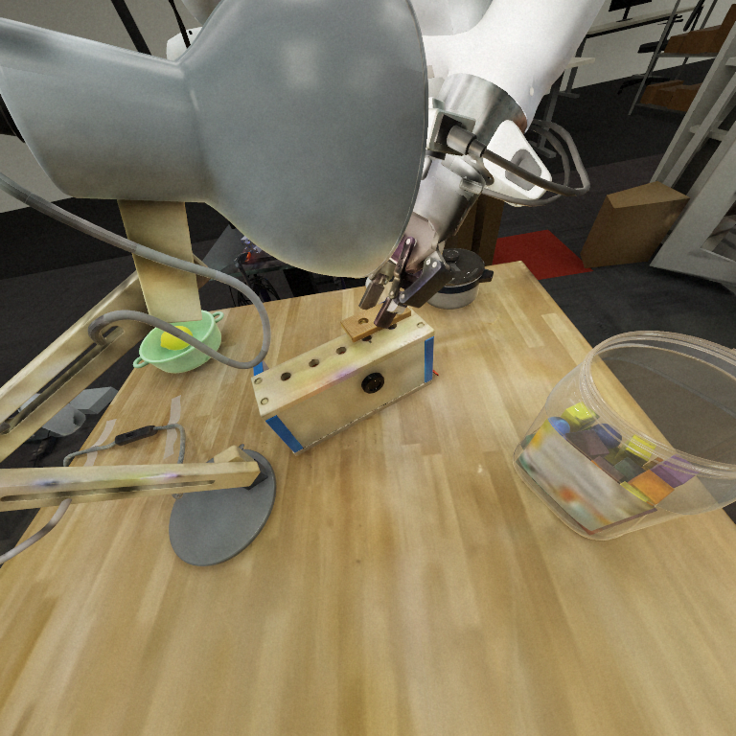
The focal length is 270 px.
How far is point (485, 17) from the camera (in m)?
0.205
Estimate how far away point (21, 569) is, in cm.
36.7
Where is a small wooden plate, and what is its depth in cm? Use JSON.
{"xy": [362, 332], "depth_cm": 34.1}
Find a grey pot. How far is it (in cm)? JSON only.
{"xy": [454, 302], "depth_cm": 54.6}
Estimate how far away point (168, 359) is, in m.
0.517
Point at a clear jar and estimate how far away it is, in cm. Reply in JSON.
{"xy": [610, 434], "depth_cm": 19.8}
